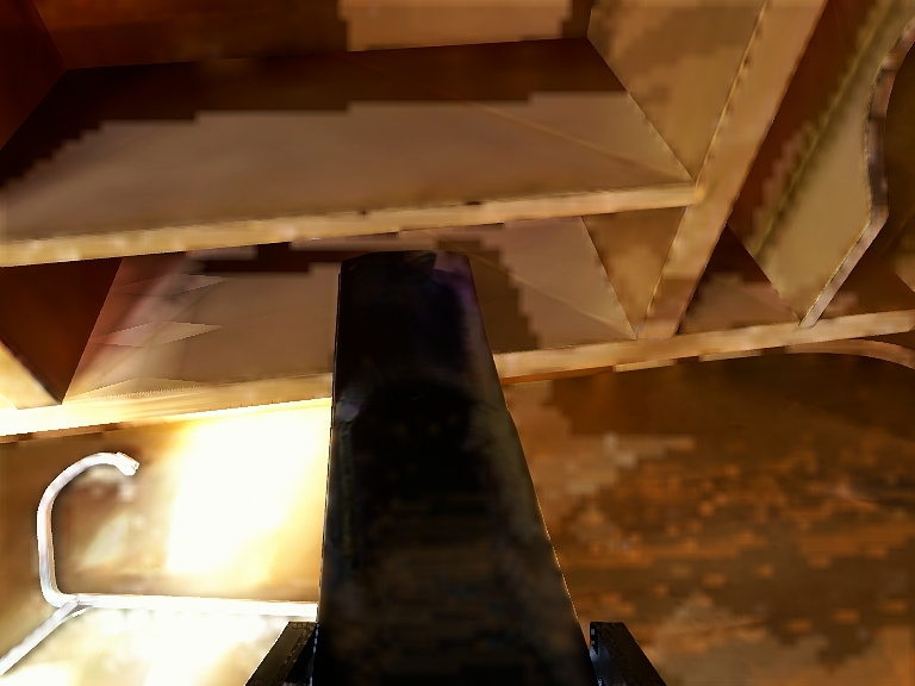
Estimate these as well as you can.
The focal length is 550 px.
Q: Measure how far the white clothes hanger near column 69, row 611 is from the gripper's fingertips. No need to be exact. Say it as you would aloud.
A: twelve inches
